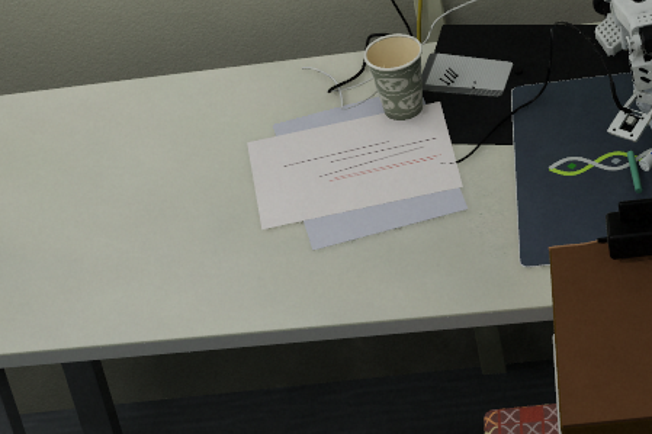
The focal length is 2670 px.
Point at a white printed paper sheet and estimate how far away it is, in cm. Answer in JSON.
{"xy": [395, 157], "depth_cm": 370.1}
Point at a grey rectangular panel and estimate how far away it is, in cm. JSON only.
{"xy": [487, 83], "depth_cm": 379.3}
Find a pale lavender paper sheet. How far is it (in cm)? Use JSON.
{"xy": [395, 215], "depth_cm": 360.5}
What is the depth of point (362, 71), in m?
3.862
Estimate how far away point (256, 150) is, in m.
3.771
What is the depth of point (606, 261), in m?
3.166
